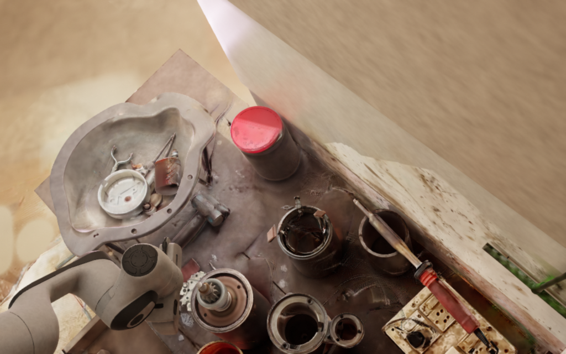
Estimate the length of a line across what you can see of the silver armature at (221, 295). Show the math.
Physical size ≈ 10.5 cm
Edges: (219, 276), (226, 326)
Apparent size = sqrt((226 - 219)^2 + (326 - 276)^2) = 50 px
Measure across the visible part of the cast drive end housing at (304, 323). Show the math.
Physical size ≈ 18.7 cm
Edges: (267, 323), (363, 323)
Apparent size = 363 - 267 = 96 px
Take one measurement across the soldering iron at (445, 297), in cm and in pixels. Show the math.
Physical size ≈ 32.9 cm
Edges: (377, 214), (484, 344)
Apparent size = sqrt((484 - 377)^2 + (344 - 214)^2) = 168 px
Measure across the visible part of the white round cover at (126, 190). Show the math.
Physical size ≈ 12.3 cm
Edges: (106, 212), (142, 175)
Apparent size = sqrt((142 - 106)^2 + (212 - 175)^2) = 52 px
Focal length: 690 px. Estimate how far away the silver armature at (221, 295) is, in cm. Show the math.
Depth = focal length * physical size / apparent size = 690 * 10.5 / 50 = 144.9 cm
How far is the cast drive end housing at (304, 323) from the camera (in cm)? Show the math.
Depth = focal length * physical size / apparent size = 690 * 18.7 / 96 = 134.4 cm
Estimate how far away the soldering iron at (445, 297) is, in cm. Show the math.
Depth = focal length * physical size / apparent size = 690 * 32.9 / 168 = 135.1 cm
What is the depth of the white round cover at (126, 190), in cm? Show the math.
Depth = focal length * physical size / apparent size = 690 * 12.3 / 52 = 163.2 cm
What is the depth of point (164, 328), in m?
1.475
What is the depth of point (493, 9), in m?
0.569
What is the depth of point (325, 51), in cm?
97.1
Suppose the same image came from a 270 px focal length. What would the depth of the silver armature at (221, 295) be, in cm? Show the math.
Depth = focal length * physical size / apparent size = 270 * 10.5 / 50 = 56.7 cm
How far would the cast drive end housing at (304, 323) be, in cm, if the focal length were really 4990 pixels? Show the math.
Depth = focal length * physical size / apparent size = 4990 * 18.7 / 96 = 972.0 cm
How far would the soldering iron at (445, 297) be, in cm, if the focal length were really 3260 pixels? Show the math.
Depth = focal length * physical size / apparent size = 3260 * 32.9 / 168 = 638.4 cm
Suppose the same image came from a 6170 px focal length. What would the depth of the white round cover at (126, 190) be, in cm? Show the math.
Depth = focal length * physical size / apparent size = 6170 * 12.3 / 52 = 1459.4 cm
